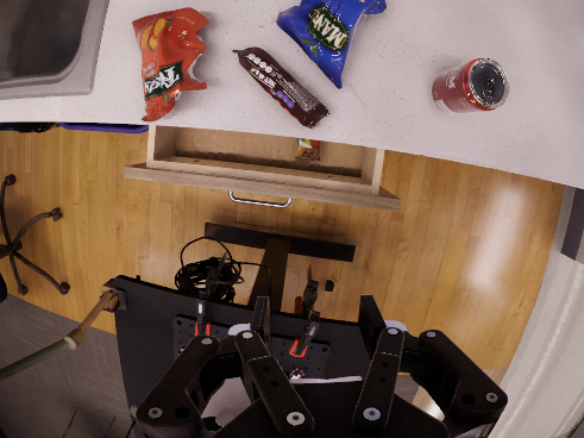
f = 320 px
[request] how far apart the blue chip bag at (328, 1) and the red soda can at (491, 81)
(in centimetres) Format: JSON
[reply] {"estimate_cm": 19.1}
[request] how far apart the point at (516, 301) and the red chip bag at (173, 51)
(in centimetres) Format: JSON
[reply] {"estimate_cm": 184.0}
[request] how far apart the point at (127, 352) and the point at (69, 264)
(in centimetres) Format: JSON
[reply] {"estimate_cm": 114.4}
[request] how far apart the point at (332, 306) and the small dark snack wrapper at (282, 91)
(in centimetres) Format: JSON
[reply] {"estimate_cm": 119.2}
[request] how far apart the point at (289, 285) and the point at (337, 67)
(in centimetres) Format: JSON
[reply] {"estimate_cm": 114.2}
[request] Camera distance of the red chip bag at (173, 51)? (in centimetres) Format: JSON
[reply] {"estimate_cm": 31.4}
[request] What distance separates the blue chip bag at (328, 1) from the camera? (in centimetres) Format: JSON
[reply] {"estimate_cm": 27.5}
